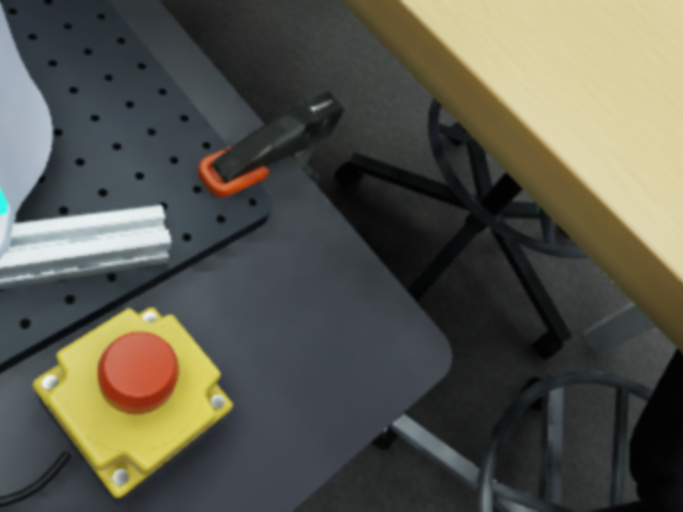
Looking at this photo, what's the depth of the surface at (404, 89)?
Approximately 178.0 cm.
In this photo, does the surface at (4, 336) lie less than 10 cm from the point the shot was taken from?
No.
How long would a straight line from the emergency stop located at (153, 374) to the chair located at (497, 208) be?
Approximately 124.0 cm.
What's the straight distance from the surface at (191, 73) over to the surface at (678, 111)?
Approximately 31.4 cm.
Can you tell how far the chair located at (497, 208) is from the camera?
Approximately 141.5 cm.
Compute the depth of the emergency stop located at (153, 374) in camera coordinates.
Approximately 25.9 cm.
